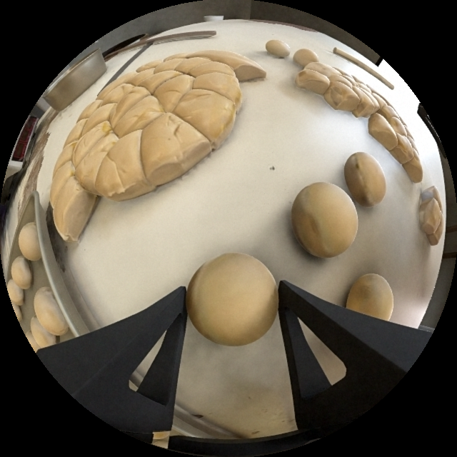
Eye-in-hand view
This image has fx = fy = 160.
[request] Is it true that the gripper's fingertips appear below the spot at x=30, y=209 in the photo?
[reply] yes
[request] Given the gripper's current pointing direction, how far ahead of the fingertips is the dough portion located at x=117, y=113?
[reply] 2.9 inches
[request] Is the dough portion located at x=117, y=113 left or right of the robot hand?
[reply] left
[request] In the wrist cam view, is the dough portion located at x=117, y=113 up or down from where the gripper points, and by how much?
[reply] up: 5.5 inches
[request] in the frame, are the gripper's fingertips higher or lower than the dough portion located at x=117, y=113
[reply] lower
